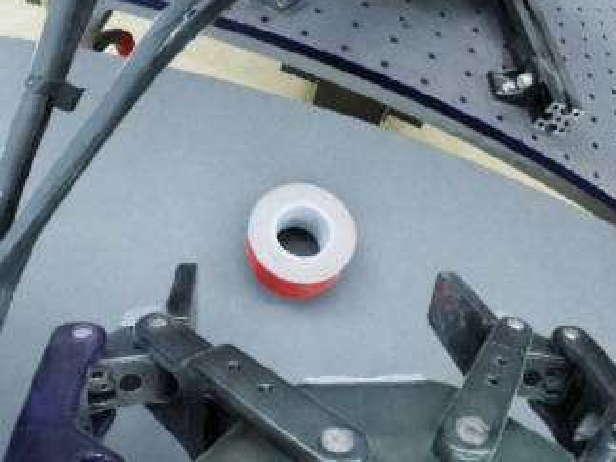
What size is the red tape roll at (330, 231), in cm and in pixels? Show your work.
Actual size ≈ 5.6 cm
Edge pixels: (300, 183), (300, 297)
Apparent size = 297 − 183 = 114 px
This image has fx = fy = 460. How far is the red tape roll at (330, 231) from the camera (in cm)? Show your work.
Distance from the camera = focal length × actual size / apparent size = 460 × 5.6 / 114 = 22.6 cm
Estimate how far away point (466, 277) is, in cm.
23.7
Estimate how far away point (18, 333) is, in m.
0.22
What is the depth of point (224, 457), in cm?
7.6
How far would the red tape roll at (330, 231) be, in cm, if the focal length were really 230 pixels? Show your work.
Distance from the camera = focal length × actual size / apparent size = 230 × 5.6 / 114 = 11.3 cm
